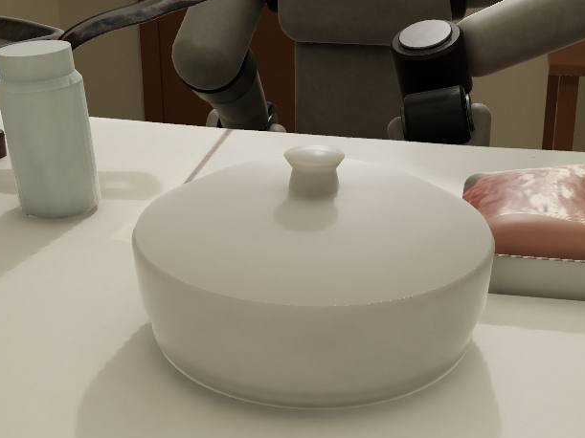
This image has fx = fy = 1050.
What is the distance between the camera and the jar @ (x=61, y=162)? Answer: Approx. 61.6 centimetres
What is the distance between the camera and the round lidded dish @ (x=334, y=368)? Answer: Approx. 42.7 centimetres
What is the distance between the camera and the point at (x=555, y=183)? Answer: Approx. 57.9 centimetres
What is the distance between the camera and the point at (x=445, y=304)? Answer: Approx. 43.5 centimetres
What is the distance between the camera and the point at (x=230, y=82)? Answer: Approx. 124.5 centimetres
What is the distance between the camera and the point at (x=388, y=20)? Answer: Approx. 117.2 centimetres
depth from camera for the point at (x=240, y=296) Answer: Approx. 42.2 centimetres
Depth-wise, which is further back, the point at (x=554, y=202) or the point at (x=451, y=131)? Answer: The point at (x=451, y=131)
